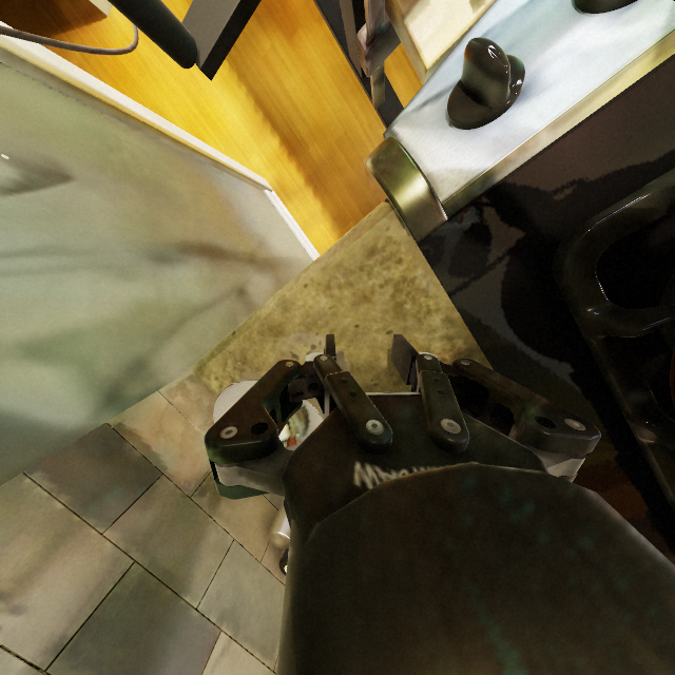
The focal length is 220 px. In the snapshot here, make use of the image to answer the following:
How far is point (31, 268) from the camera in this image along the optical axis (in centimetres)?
22.2

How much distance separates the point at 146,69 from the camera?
0.960 meters

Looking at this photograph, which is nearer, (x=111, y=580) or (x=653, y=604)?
(x=653, y=604)

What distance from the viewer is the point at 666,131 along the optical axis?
13.3 centimetres

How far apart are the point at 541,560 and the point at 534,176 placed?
8.58 inches

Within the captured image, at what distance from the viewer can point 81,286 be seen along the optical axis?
0.249m

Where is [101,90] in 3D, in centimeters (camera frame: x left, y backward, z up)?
(44.9, -41.8, 47.1)

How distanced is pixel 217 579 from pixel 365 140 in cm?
125.4

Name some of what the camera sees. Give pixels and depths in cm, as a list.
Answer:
- stove knob [479, 79]: 14.3 cm
- stove grate [644, 411]: 16.4 cm

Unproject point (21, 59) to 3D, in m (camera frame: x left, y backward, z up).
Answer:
(0.459, -0.319, 0.404)

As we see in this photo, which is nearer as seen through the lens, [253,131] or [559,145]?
[559,145]

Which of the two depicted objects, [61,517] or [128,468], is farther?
[128,468]

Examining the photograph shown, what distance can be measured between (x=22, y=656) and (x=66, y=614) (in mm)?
17

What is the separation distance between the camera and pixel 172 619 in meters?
0.170

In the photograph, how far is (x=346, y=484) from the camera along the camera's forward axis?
2.37 inches

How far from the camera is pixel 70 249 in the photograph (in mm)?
258

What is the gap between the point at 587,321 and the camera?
0.149 meters

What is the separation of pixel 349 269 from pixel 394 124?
0.422ft
